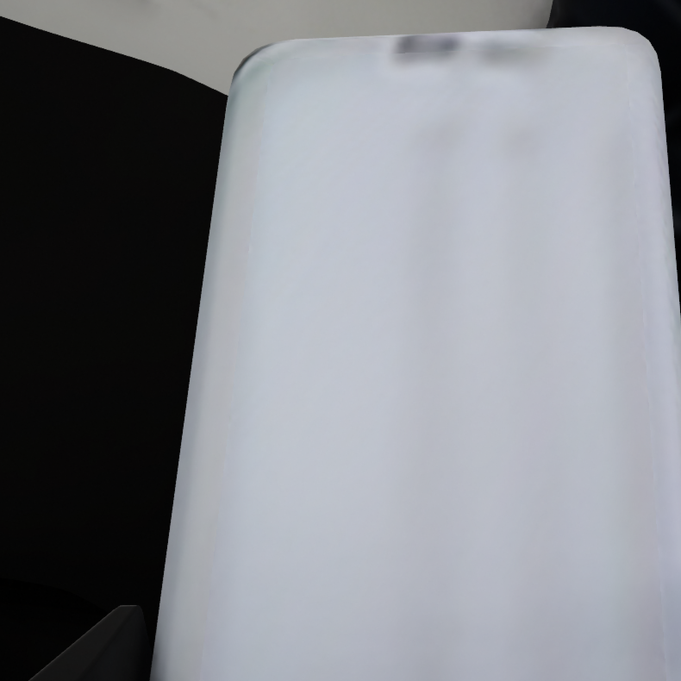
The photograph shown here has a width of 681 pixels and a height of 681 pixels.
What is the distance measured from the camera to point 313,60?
0.128 m

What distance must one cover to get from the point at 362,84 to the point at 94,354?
0.110 meters

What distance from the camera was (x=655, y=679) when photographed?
9.7 centimetres

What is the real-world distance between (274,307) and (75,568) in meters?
0.107

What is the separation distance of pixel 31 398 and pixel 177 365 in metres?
0.036

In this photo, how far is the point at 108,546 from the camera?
0.189 metres

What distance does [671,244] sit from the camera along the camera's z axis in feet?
0.390

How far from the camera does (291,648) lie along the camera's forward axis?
100 mm

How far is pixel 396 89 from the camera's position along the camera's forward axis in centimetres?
12.6

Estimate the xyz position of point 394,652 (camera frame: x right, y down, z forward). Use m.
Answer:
(0.007, 0.038, 0.099)

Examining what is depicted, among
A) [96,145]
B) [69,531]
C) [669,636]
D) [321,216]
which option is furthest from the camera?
[96,145]

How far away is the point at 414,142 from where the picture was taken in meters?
0.122

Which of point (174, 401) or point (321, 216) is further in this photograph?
point (174, 401)

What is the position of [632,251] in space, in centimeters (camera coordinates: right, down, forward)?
(4.3, -1.3, 11.5)

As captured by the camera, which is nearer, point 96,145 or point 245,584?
point 245,584

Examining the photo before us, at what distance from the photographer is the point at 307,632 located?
10.0 cm

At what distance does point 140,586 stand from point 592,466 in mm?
122

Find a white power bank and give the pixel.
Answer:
[421,374]
